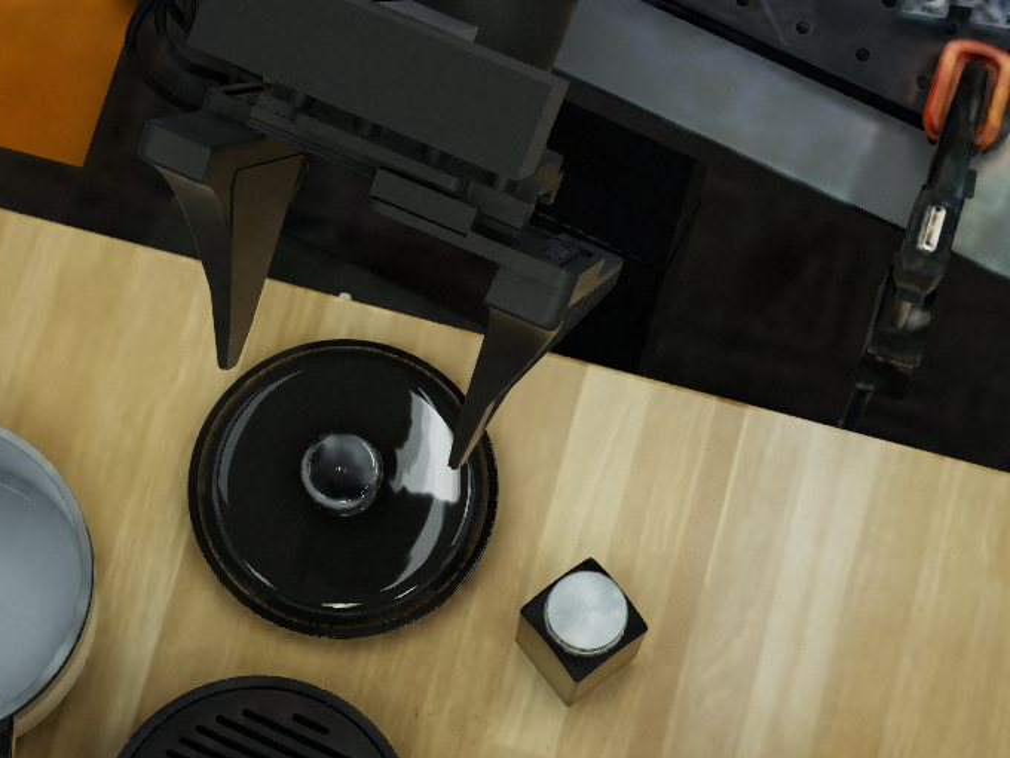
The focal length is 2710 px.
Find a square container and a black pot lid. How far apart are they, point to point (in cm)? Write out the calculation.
Square container: at (605, 629), depth ≈ 99.1 cm
Black pot lid: at (281, 489), depth ≈ 105.5 cm
Gap in the image plane ≈ 13.2 cm
Depth gap = 105.5 - 99.1 = 6.4 cm
Straight-line distance = sqrt(gap in the image plane^2 + depth gap^2) = sqrt(13.2^2 + 6.4^2) = 14.7 cm
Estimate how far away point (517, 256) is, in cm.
71.5
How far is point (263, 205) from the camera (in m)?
0.802
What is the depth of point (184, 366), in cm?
108.7
